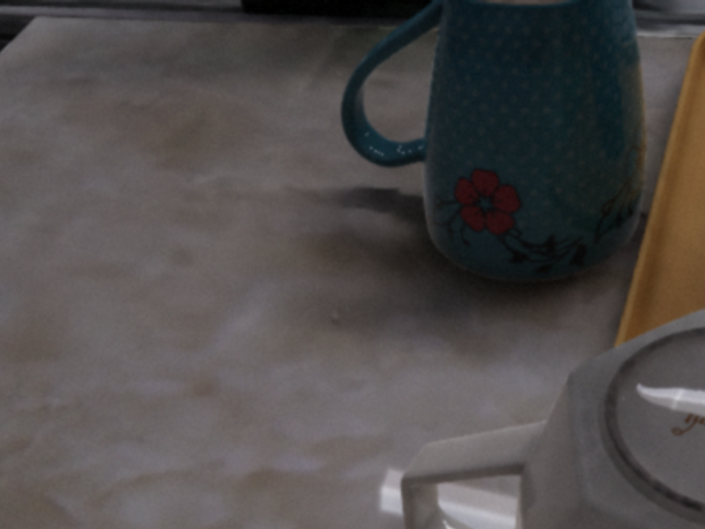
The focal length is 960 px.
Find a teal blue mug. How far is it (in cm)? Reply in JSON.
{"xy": [576, 186], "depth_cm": 33.0}
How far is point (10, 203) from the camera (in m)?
0.472
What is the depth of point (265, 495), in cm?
32.4
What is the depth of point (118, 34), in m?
0.563
